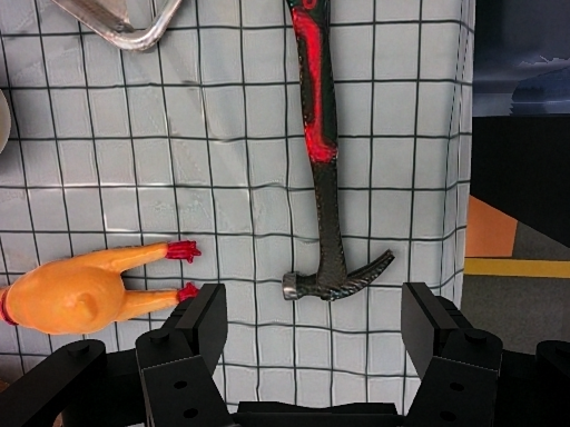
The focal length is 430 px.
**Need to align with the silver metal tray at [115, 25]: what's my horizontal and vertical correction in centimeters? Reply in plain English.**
Along its own axes, the gripper should go toward the silver metal tray by 17.0 cm to the left and 14.8 cm up.

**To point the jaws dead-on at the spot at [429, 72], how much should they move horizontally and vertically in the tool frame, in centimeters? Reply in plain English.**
The sideways and vertical offset from the gripper's axis to the spot at [429, 72] is 10.0 cm to the right and 10.6 cm up.

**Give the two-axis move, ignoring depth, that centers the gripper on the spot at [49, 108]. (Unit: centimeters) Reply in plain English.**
Aiming the tool tip at the spot at [49, 108] without moving forward requires 24.6 cm to the left and 7.8 cm up.

